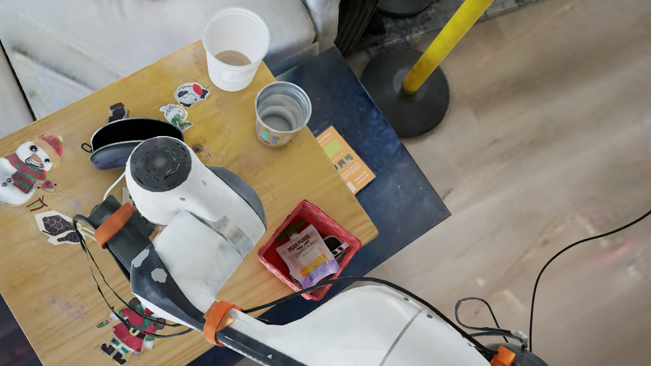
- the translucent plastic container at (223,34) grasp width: 0.1 meters
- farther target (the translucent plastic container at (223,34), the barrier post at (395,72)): the barrier post
